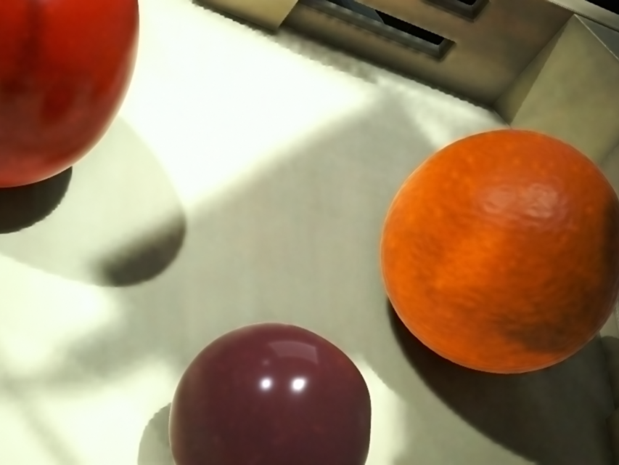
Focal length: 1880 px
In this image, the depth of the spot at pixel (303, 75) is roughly 60.5 cm.
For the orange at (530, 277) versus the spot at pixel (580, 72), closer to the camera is the orange at (530, 277).
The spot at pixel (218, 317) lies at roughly 51.8 cm from the camera.
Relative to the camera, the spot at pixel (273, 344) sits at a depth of 45.4 cm.
